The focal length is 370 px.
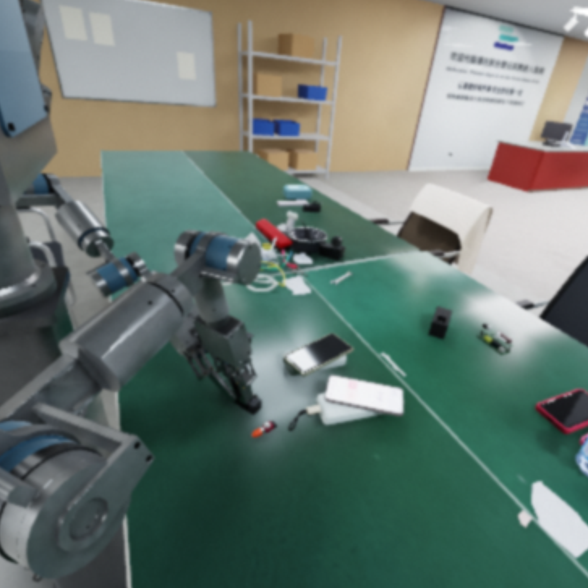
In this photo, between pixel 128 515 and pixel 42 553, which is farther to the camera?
pixel 128 515

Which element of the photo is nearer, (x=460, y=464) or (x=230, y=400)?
(x=460, y=464)

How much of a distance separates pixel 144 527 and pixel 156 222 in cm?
137.4

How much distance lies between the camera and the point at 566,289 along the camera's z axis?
4.664 ft

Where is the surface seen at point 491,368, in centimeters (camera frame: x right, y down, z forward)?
(53.2, 19.7, 93.0)

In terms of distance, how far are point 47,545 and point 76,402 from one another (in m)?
0.156

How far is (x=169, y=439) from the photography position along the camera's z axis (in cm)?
71.9

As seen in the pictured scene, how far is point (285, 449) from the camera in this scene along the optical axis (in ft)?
2.314

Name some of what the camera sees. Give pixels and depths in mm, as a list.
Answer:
- red phone (579,412): 789 mm

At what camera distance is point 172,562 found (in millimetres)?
540

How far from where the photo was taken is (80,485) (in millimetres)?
236

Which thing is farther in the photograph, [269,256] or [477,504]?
[269,256]

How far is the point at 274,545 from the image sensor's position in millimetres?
561

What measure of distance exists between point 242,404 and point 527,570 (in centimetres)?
55.9

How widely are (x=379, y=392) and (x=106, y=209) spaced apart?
1.614m

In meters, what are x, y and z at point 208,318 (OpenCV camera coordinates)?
(-0.128, 0.037, 0.580)

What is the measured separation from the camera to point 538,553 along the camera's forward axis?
1.810 ft

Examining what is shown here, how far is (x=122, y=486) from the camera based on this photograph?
258mm
